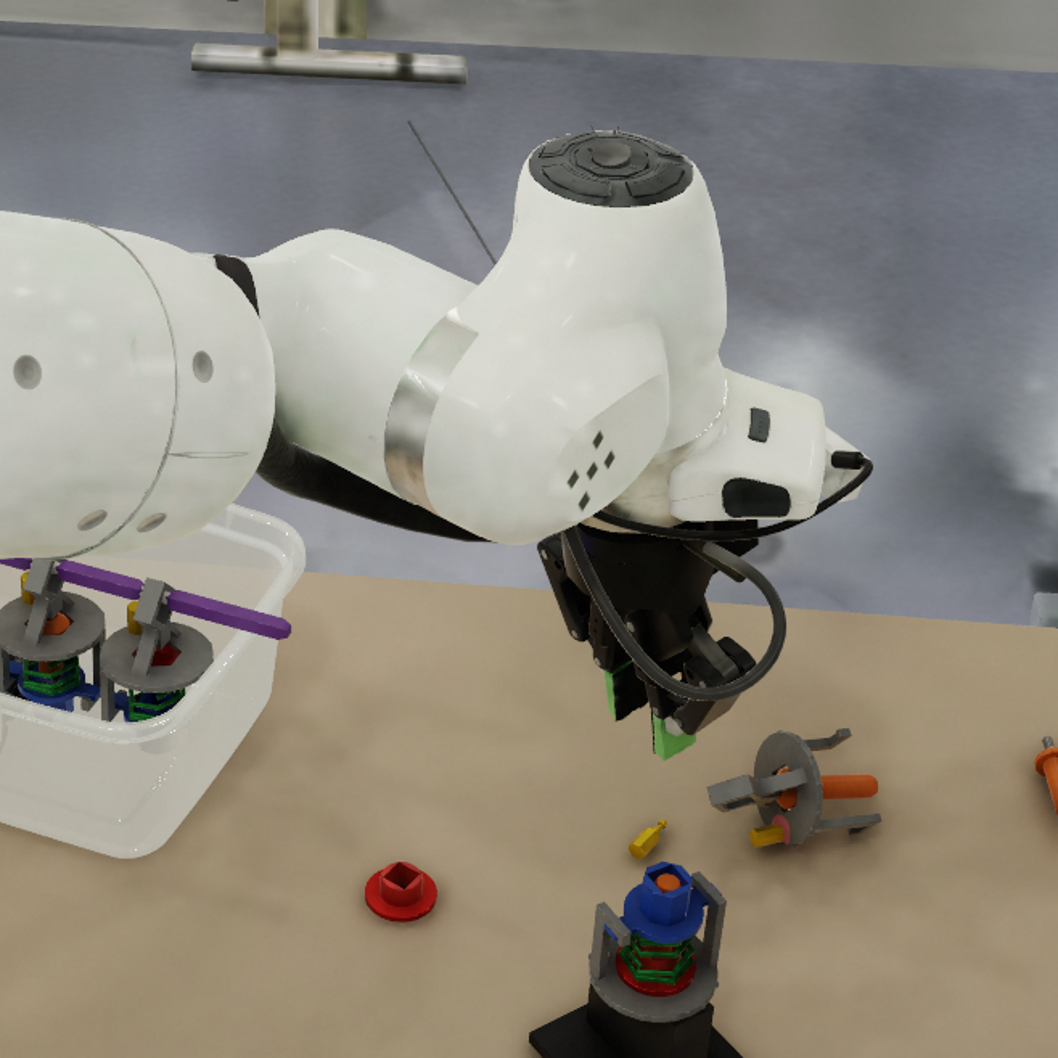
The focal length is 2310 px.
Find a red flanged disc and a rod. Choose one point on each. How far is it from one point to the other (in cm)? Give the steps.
Red flanged disc: at (389, 909), depth ≈ 126.4 cm
Rod: at (259, 623), depth ≈ 126.6 cm
Difference across the image ≈ 17.2 cm
Depth difference = 126.6 - 126.4 = 0.2 cm
Total distance = sqrt(difference across the image^2 + depth difference^2) = sqrt(17.2^2 + 0.2^2) = 17.2 cm
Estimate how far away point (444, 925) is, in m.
1.261
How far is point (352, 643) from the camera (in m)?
1.459
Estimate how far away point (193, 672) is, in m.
1.297
